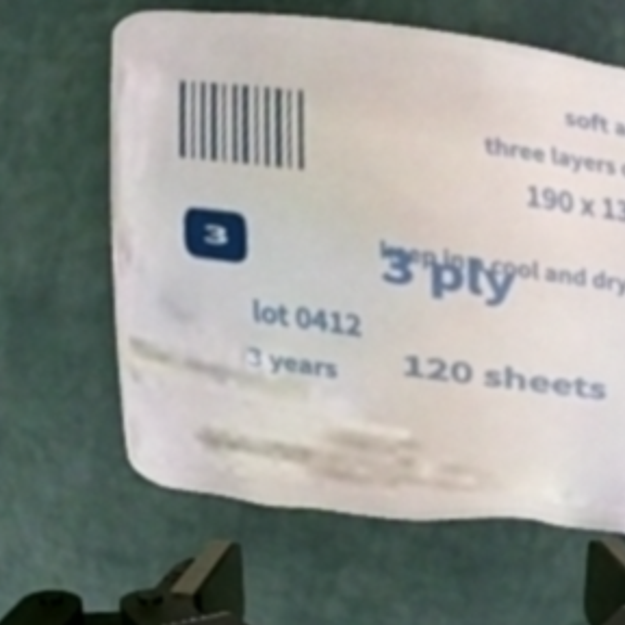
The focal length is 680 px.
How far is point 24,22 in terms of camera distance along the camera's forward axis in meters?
0.249

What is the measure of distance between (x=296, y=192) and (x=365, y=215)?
17mm

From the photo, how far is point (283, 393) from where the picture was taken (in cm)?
16.3

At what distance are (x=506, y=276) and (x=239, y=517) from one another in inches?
6.49

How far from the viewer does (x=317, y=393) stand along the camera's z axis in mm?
162

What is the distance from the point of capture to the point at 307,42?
0.154 m

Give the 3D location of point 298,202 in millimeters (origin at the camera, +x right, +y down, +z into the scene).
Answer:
(-3, -26, 157)

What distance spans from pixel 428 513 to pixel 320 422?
36 mm

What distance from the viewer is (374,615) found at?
0.266 m

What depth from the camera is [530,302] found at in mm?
152

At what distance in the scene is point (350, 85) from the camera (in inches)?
6.02

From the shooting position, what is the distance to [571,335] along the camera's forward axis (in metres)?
0.152

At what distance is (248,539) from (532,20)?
0.759ft

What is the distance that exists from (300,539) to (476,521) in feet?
0.232

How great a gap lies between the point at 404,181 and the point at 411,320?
0.032m

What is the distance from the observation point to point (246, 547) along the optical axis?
0.269 metres

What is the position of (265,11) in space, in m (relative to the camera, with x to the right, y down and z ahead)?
(-0.019, -0.112, 0.236)

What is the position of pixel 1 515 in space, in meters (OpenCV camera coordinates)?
(-0.147, 0.094, 0.285)
